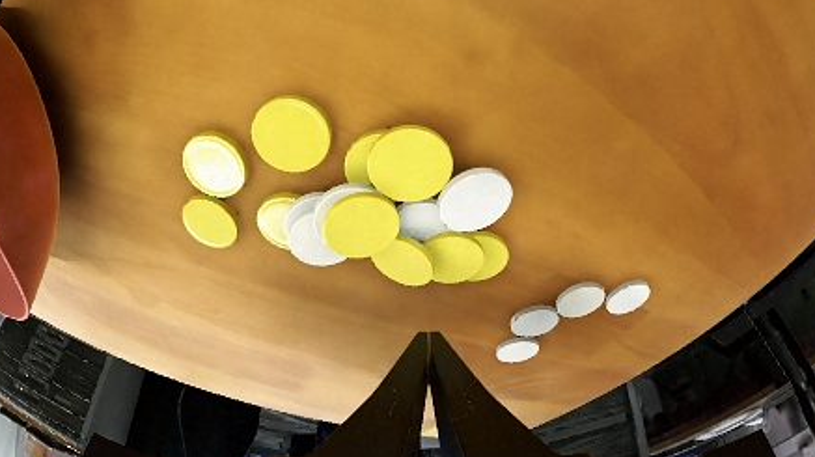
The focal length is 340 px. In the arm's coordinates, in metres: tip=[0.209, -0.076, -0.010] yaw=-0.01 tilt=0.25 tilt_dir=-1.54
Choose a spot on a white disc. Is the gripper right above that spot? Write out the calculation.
White disc: at (312, 245)
Going straight down, the gripper lands at: (427, 277)
Gap right in the picture: about -0.045 m
Gap up in the picture: about 0.025 m
Picture right, in the arm's axes = (cos(yaw), sin(yaw)) = (cos(-0.01), sin(-0.01)) = (1.000, -0.010)
Picture up, in the arm's axes = (-sin(yaw), cos(yaw)) = (0.010, 1.000)
Move = gap right * picture right + gap up * picture up = -0.045 * (1.000, -0.010) + 0.025 * (0.010, 1.000) = (-0.045, 0.025) m
Target = tip + move = (0.209, -0.076) + (-0.045, 0.025) = (0.164, -0.051) m
Length of the move = sqrt((-0.045)^2 + 0.025^2) = 0.051 m
Lined up (within 0.02 m)? 0.051 >= 0.02, so no
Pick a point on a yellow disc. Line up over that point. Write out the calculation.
Yellow disc: at (409, 155)
Going straight down, the gripper lands at: (427, 277)
Gap right in the picture: about -0.007 m
Gap up in the picture: about 0.060 m
Picture right, in the arm's axes = (cos(yaw), sin(yaw)) = (cos(-0.01), sin(-0.01)) = (1.000, -0.010)
Picture up, in the arm's axes = (-sin(yaw), cos(yaw)) = (0.010, 1.000)
Move = gap right * picture right + gap up * picture up = -0.007 * (1.000, -0.010) + 0.060 * (0.010, 1.000) = (-0.006, 0.060) m
Target = tip + move = (0.209, -0.076) + (-0.006, 0.060) = (0.203, -0.016) m
Length of the move = sqrt((-0.006)^2 + 0.060^2) = 0.060 m
Lined up before moving (within 0.02 m)? 0.060 >= 0.02, so no
